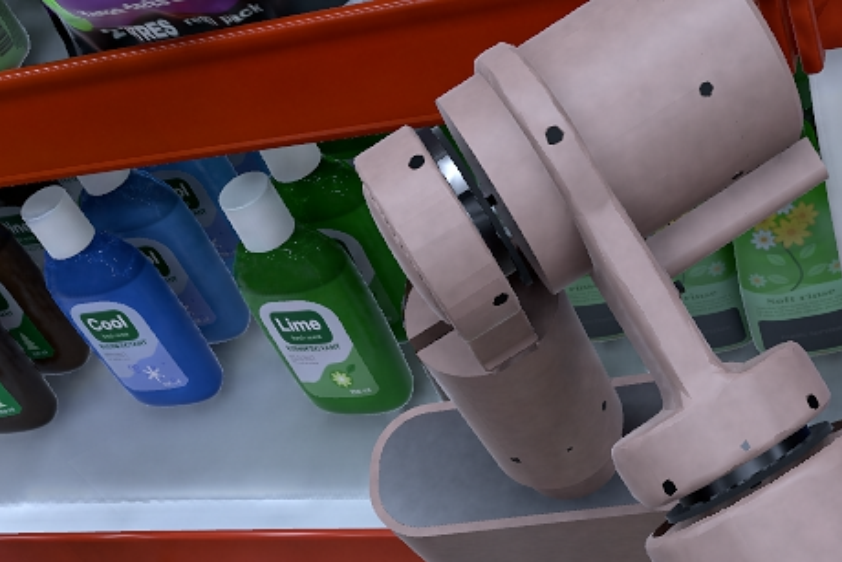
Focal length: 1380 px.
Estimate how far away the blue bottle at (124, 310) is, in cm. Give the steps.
True size: about 17.4 cm
Edges: (36, 192), (195, 404)
Size in the image = sqrt((195 - 36)^2 + (404 - 192)^2) = 265 px
Depth = focal length * true size / size in the image = 1380 * 17.4 / 265 = 90.6 cm
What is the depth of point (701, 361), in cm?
33.5
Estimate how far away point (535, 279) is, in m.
0.39
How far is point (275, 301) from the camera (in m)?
0.78
